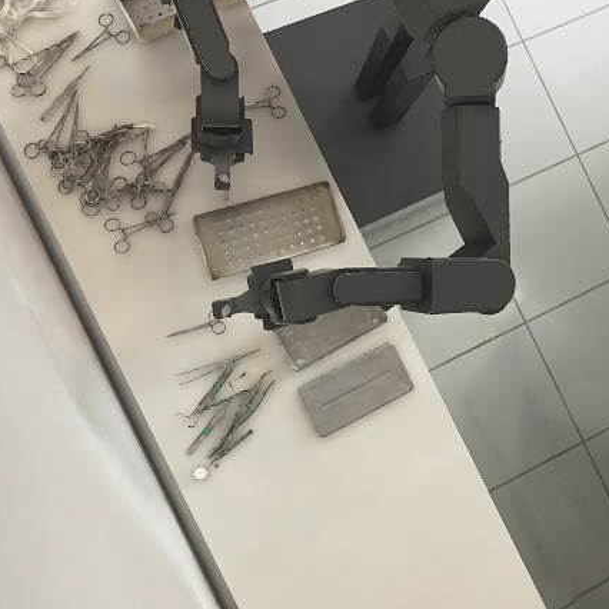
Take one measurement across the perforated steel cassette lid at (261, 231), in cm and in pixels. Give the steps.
Actual span ≈ 26.7 cm
Edges: (200, 249), (337, 209)
Span in the image = √((337 − 200)² + (249 − 209)²) = 143 px
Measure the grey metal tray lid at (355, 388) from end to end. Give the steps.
Actual span ≈ 20.0 cm
Edges: (308, 413), (404, 364)
Span in the image = √((404 − 308)² + (413 − 364)²) = 108 px
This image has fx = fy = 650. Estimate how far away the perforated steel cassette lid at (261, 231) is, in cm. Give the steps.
Depth = focal length × actual span ÷ span in the image = 650 × 26.7 ÷ 143 = 121.4 cm
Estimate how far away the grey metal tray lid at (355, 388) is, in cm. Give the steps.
Depth = focal length × actual span ÷ span in the image = 650 × 20.0 ÷ 108 = 120.4 cm
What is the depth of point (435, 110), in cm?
189.9
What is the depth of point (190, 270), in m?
1.190
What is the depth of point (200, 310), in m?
1.186
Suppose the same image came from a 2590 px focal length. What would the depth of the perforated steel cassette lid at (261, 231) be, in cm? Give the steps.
Depth = focal length × actual span ÷ span in the image = 2590 × 26.7 ÷ 143 = 483.6 cm
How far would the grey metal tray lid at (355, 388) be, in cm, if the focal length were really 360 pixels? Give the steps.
Depth = focal length × actual span ÷ span in the image = 360 × 20.0 ÷ 108 = 66.7 cm
